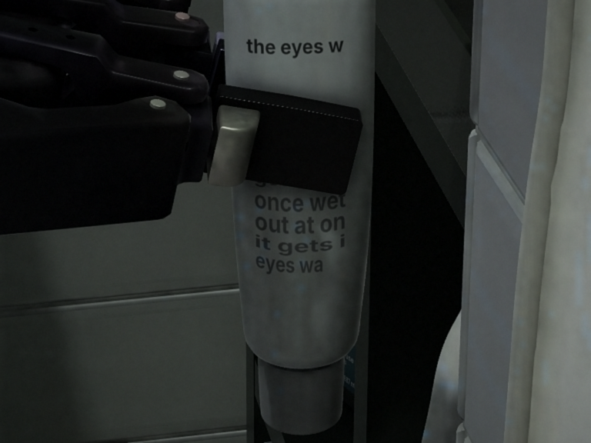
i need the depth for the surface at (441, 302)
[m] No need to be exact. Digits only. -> 0.79
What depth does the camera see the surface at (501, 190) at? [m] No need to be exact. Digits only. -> 0.49
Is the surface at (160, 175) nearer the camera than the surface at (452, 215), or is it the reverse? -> surface at (160, 175)
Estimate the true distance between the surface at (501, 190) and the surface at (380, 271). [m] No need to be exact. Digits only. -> 0.29
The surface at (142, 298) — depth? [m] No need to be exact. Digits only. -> 1.04
